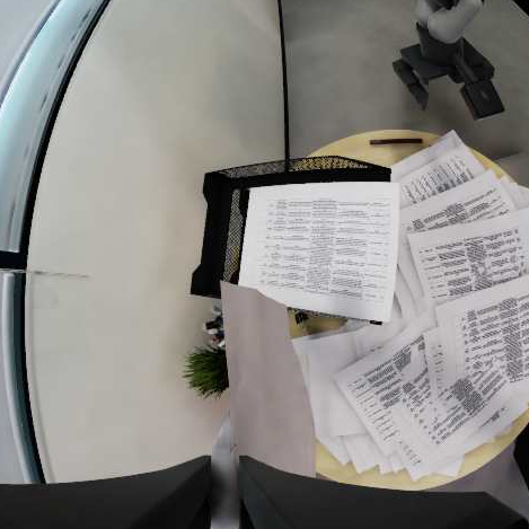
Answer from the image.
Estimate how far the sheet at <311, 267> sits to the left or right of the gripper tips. Roughly 136 mm right.
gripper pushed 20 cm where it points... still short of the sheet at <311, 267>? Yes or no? Yes.
